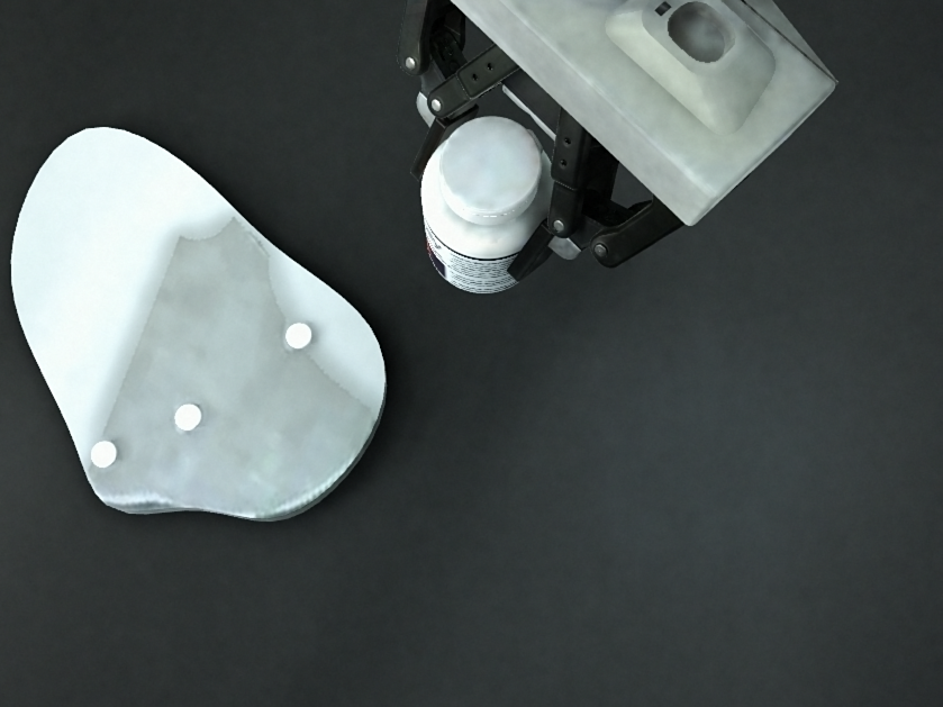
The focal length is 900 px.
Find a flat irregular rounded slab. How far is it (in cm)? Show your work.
Pixel: (183, 292)
Edges: (78, 455), (265, 237)
Size in pixels = sqrt((265 - 78)^2 + (455 - 237)^2) = 287 px
Real size: about 15.3 cm
Depth = focal length * real size / size in pixels = 900 * 15.3 / 287 = 48.0 cm
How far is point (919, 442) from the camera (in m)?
0.447
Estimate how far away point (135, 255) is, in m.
0.503
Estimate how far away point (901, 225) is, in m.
0.481
